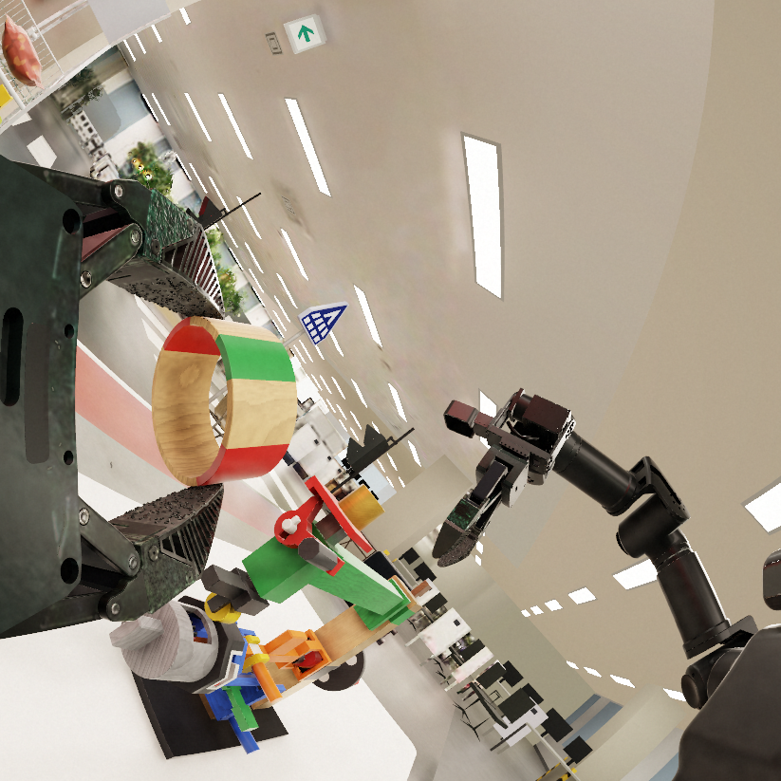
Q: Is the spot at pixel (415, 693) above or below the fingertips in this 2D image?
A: below
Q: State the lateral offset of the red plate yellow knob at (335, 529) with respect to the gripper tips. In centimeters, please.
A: right by 4.6 centimeters
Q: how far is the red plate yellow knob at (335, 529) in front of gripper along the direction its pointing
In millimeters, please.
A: 56 millimeters
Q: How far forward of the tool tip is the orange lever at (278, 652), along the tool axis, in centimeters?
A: 14.5 centimeters
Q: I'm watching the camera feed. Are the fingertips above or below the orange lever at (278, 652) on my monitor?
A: above
